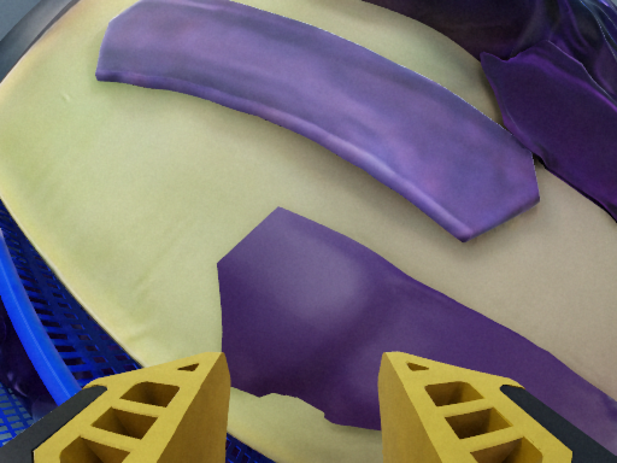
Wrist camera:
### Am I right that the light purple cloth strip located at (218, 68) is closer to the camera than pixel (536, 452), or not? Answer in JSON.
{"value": false}

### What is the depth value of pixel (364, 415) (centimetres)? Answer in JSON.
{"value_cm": 17.8}

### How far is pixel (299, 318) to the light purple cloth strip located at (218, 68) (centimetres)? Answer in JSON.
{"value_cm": 21.3}

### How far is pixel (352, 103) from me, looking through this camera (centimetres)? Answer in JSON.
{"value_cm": 22.8}

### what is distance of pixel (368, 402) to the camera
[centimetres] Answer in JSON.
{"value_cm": 18.0}

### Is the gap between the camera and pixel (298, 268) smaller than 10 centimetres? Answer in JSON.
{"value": false}

